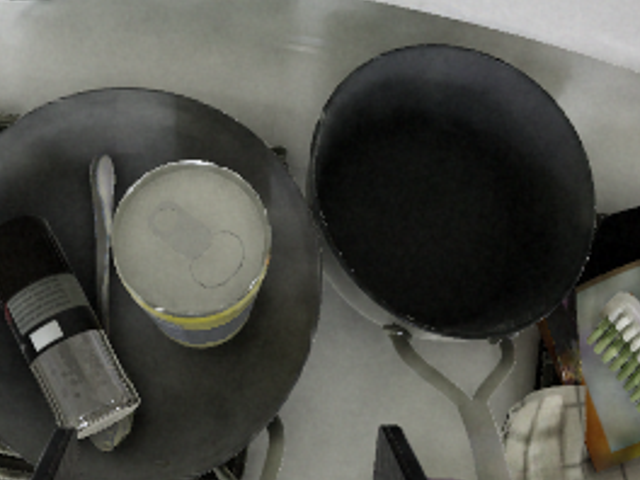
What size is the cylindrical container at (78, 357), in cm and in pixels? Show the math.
True size ≈ 10.5 cm
Opposite edges: (11, 242), (106, 426)
Size in the image = √((106 − 11)² + (426 − 242)²) = 207 px
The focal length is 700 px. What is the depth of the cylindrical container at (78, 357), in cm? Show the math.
Depth = focal length × true size / size in the image = 700 × 10.5 / 207 = 35.5 cm
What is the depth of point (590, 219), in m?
0.340
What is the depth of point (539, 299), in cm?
35.9
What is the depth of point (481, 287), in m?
0.422
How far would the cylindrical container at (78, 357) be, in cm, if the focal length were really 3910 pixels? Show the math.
Depth = focal length × true size / size in the image = 3910 × 10.5 / 207 = 198.3 cm
